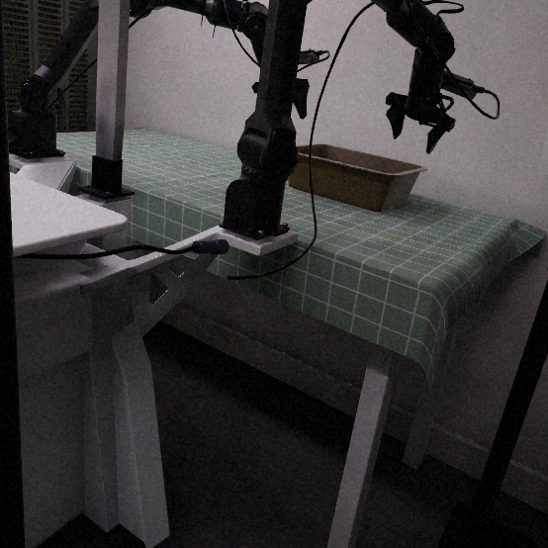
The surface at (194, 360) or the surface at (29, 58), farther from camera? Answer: surface at (194, 360)
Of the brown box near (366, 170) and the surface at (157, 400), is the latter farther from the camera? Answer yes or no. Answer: Yes.
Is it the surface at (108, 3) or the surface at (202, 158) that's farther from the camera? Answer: surface at (202, 158)
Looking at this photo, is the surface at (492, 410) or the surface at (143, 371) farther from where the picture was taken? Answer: surface at (492, 410)
